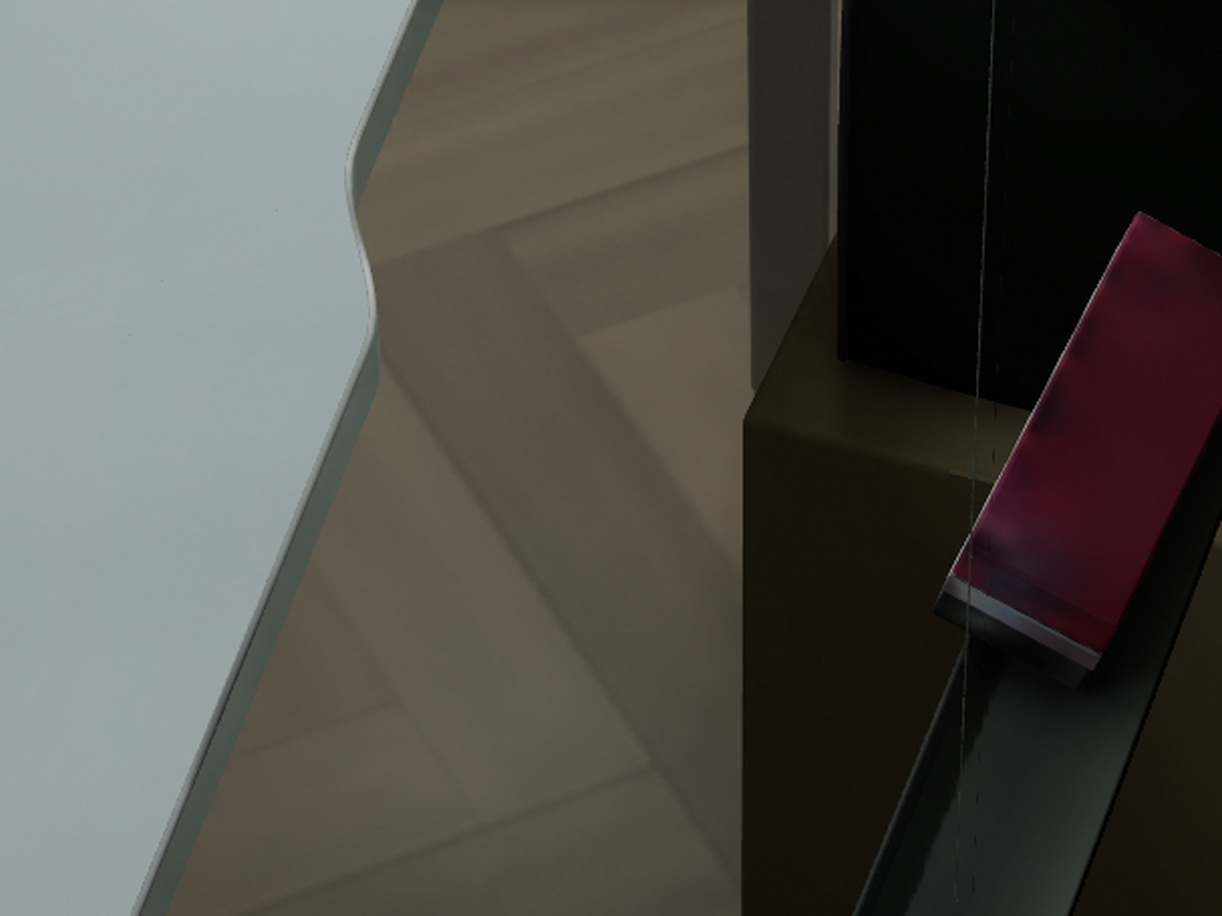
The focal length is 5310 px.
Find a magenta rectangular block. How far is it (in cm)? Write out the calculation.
Pixel: (1166, 311)
Edges: (1032, 412), (1185, 490)
Span in the image = sqrt((1185 - 1032)^2 + (490 - 412)^2) = 172 px
Real span: about 4.4 cm
Depth = focal length * real span / span in the image = 5310 * 4.4 / 172 = 135.8 cm
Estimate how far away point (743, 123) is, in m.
2.775
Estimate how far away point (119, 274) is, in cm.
167.1
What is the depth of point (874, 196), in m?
1.986
